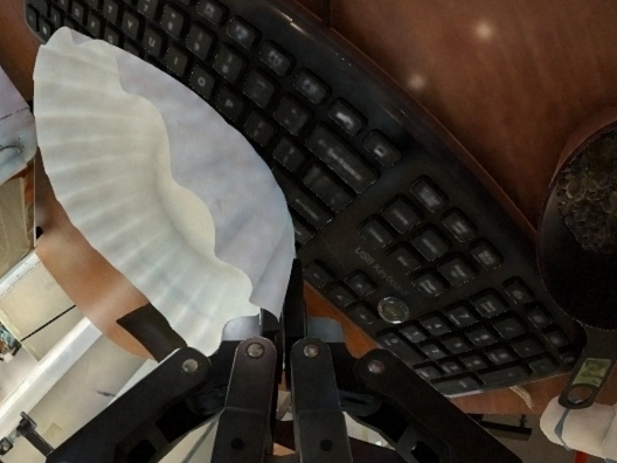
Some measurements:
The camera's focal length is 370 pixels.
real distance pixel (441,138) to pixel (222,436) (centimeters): 12
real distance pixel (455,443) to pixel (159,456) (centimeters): 9
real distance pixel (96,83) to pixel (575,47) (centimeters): 18
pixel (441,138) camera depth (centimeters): 14
